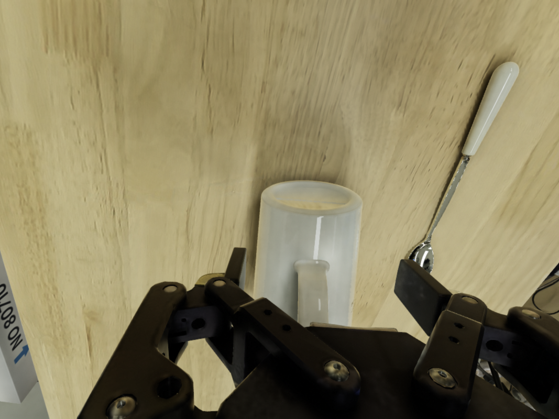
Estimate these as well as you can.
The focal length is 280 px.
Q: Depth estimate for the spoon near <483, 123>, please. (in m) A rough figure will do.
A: about 0.20 metres
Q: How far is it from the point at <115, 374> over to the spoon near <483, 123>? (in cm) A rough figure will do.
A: about 25 centimetres
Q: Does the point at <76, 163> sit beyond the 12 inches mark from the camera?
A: no
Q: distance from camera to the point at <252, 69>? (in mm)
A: about 187 millimetres
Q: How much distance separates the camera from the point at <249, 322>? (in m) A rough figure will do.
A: about 0.09 metres
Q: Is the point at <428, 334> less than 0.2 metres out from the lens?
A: yes
